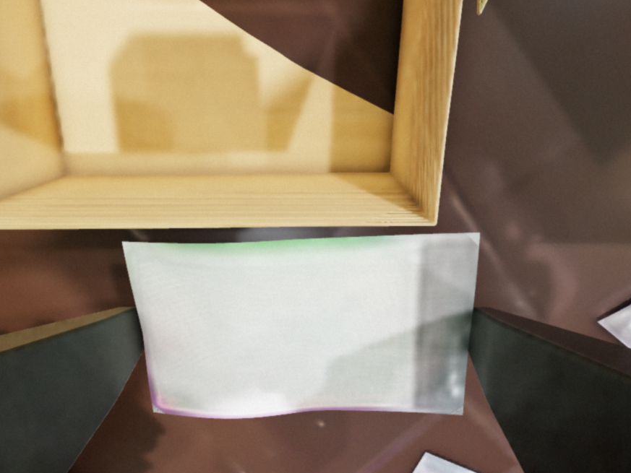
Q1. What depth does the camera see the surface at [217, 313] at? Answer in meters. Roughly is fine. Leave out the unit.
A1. 0.09

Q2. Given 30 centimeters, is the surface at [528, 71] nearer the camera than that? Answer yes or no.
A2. Yes

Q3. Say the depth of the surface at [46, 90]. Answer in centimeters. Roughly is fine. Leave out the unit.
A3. 14

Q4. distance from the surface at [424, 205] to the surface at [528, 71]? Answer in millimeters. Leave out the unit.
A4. 66

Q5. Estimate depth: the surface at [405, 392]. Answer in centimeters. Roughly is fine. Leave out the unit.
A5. 10

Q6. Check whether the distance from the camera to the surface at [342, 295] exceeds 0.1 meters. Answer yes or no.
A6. No

